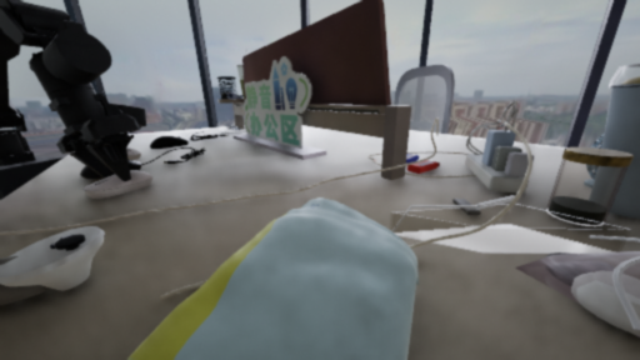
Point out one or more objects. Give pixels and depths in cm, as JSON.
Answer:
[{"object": "power strip plugs", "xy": [496, 155], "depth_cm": 39.9}, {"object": "black mouse", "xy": [158, 144], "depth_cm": 78.1}, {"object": "white mouse", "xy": [108, 184], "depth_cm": 39.9}, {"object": "hand controller", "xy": [73, 264], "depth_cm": 18.6}]

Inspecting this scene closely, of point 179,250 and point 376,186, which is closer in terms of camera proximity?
point 179,250

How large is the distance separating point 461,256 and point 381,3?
0.42 m

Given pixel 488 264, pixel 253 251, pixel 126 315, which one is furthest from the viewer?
pixel 488 264

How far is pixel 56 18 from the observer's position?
1.176 feet

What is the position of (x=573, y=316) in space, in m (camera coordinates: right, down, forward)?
(0.179, 0.097, 0.170)

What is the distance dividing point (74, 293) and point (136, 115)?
34.5cm

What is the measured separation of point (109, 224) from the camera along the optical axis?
31.1 centimetres

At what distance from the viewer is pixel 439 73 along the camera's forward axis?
1420 millimetres

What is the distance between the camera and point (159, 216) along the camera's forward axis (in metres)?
0.33

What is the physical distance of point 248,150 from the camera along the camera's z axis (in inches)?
28.99

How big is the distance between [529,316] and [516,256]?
0.08 metres

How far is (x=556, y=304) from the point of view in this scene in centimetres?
18.0

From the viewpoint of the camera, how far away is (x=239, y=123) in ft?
4.02

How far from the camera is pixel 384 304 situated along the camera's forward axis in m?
0.10

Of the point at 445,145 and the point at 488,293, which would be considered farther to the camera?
the point at 445,145

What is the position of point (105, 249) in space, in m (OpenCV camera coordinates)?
(-0.231, 0.075, 0.259)

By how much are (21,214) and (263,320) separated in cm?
47.4
